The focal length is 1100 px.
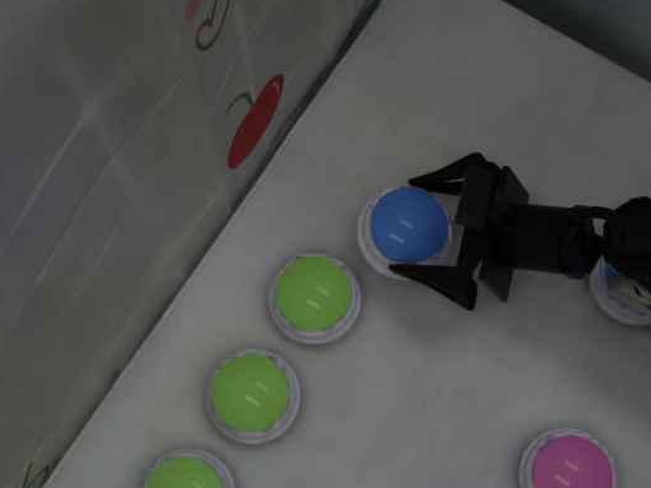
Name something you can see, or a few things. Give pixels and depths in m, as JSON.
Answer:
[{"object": "round button", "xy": [389, 219], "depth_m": 0.978}, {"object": "green button", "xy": [236, 393], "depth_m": 0.991}]

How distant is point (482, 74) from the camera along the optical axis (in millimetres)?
1107

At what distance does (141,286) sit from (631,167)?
0.487 metres

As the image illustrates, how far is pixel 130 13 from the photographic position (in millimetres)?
638

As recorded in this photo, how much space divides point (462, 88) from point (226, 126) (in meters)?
0.294

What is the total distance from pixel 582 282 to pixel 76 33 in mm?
605

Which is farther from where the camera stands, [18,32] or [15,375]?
[15,375]

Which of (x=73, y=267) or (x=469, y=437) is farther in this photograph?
(x=469, y=437)

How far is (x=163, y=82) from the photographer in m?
0.736

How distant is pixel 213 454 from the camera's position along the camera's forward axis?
102.1 cm

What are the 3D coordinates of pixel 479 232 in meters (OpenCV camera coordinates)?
(0.129, -0.010, 0.927)

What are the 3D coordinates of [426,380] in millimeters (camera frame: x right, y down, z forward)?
(94, 128, 1031)

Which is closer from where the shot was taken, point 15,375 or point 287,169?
point 15,375

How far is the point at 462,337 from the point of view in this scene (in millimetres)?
1040

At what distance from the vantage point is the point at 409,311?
3.439ft

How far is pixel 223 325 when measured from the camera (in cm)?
105.2

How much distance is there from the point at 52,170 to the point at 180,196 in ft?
0.810

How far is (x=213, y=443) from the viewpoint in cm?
102.3
